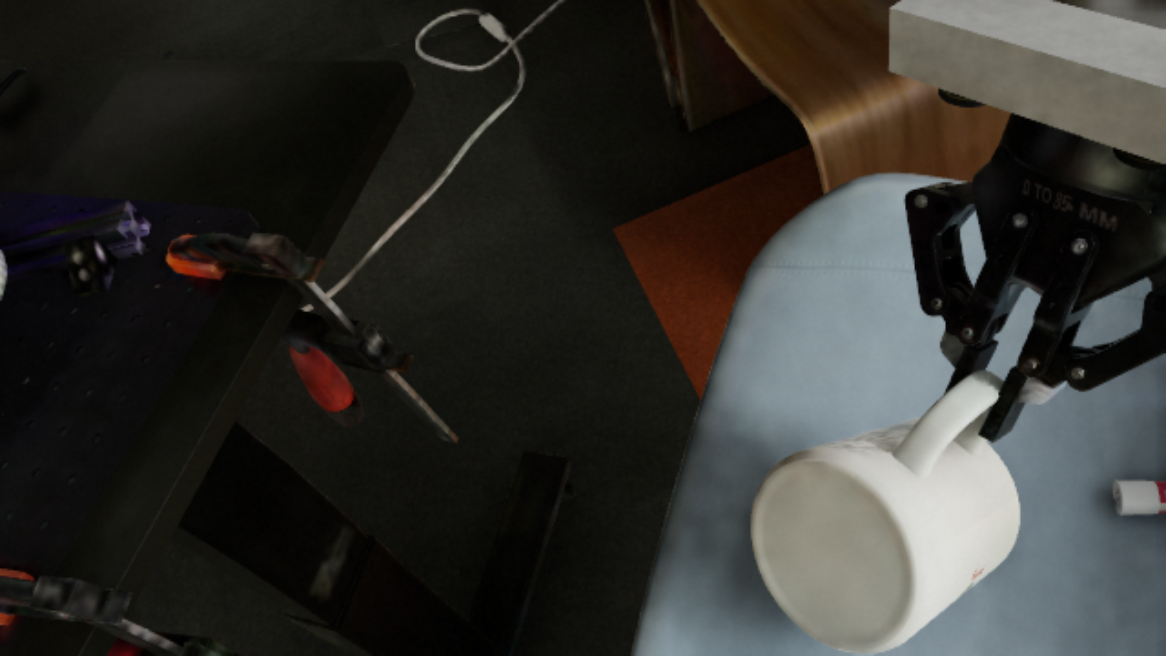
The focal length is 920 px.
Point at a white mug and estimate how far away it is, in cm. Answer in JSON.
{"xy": [937, 518], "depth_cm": 40.9}
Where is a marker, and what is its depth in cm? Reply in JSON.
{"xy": [1146, 494], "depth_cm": 48.4}
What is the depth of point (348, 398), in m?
0.699
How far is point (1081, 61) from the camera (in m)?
0.280
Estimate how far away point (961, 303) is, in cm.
42.2
